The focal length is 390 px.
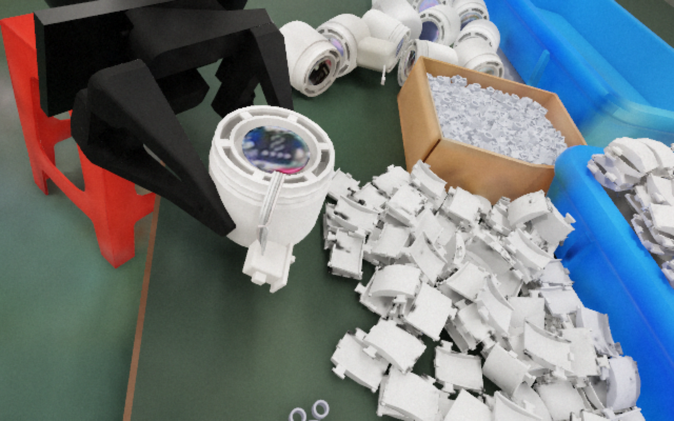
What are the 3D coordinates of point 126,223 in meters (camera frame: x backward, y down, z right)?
(-0.957, 0.032, -0.511)

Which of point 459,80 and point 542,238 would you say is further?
point 459,80

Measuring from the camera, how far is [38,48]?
0.500 feet

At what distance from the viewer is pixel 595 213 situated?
0.275m

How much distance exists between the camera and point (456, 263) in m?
0.263

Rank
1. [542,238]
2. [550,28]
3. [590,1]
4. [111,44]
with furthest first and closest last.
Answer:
[590,1]
[550,28]
[542,238]
[111,44]

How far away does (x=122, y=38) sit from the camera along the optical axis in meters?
0.172

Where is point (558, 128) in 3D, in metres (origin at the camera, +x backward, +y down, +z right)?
(-0.403, -0.084, 0.227)

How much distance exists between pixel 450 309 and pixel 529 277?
7.1 centimetres

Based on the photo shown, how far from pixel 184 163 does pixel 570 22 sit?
86.1 centimetres

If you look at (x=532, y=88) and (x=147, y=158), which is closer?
(x=147, y=158)

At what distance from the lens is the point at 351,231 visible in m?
0.276

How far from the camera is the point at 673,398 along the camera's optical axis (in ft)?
0.751

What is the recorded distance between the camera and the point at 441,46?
1.372ft

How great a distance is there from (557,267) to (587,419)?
11.6cm

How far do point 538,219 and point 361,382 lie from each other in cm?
18.5

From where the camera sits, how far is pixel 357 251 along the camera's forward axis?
271mm
